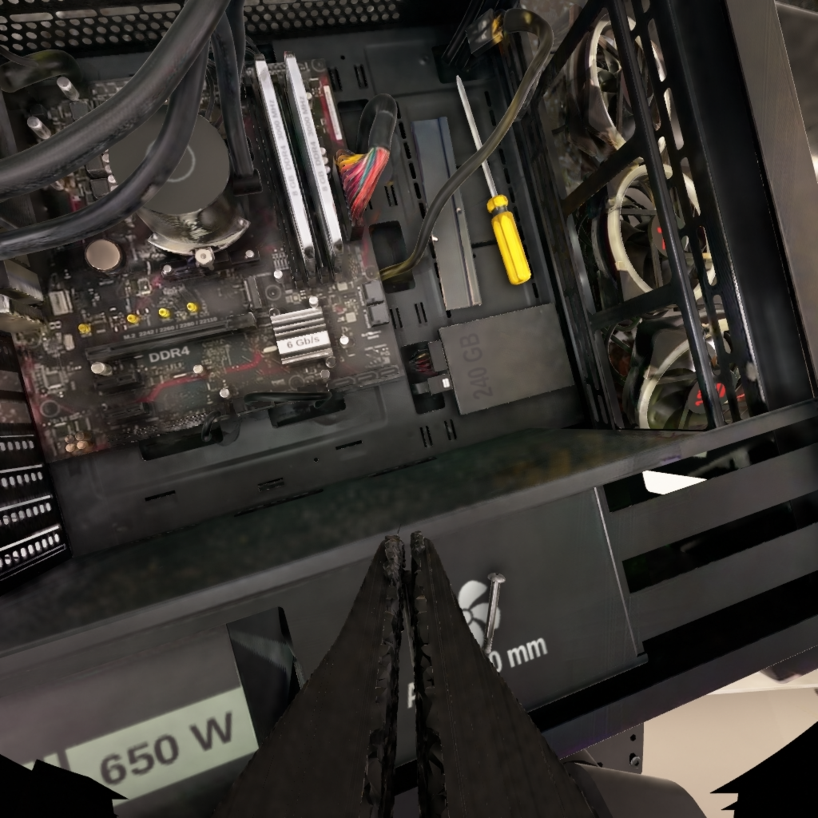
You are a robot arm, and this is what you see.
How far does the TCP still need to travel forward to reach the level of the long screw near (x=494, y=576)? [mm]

32

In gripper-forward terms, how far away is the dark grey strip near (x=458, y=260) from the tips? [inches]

11.3

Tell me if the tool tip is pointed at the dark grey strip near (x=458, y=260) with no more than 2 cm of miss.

Nope

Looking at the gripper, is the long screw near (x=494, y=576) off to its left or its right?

right

